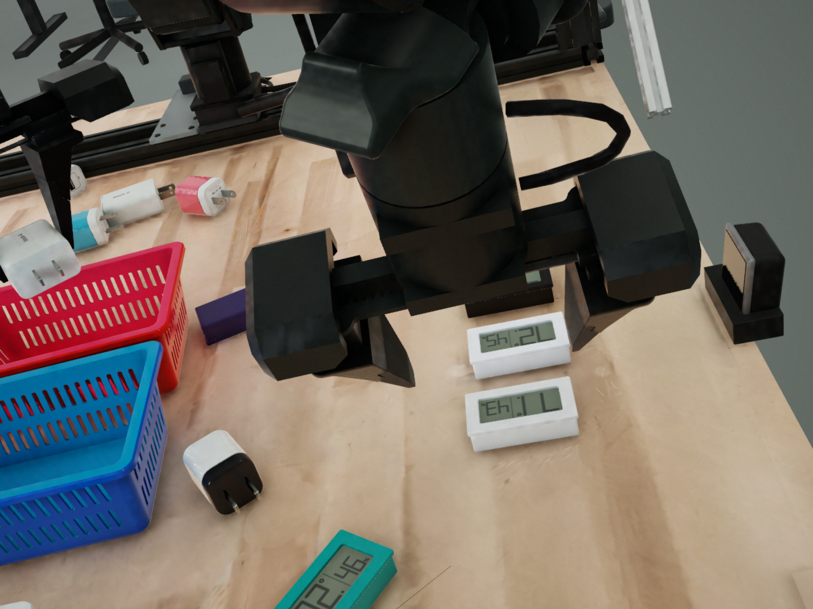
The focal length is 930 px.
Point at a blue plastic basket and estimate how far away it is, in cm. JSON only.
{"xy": [60, 517], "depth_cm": 47.8}
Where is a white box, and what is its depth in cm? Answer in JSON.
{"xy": [553, 397], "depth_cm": 48.8}
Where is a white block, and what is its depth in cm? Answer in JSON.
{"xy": [30, 270], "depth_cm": 56.1}
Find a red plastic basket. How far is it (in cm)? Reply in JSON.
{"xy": [142, 330], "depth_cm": 55.8}
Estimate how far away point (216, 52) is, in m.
0.883
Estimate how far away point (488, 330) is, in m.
0.548
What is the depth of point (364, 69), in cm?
26.4
